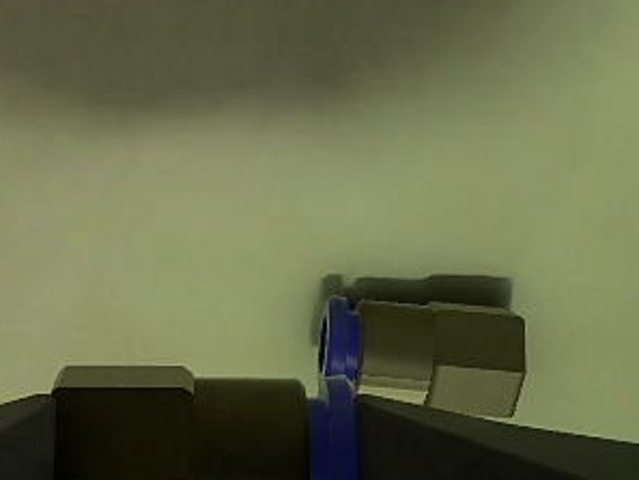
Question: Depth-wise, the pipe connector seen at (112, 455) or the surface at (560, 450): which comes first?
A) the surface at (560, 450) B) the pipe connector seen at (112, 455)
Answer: A

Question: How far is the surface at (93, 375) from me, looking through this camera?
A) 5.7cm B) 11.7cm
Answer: B

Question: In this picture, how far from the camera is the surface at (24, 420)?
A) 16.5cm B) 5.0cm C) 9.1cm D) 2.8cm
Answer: C

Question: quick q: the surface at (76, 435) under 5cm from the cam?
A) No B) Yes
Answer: A

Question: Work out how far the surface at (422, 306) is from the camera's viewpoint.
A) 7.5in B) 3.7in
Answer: A

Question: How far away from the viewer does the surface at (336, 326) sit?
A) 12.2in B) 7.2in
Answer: B

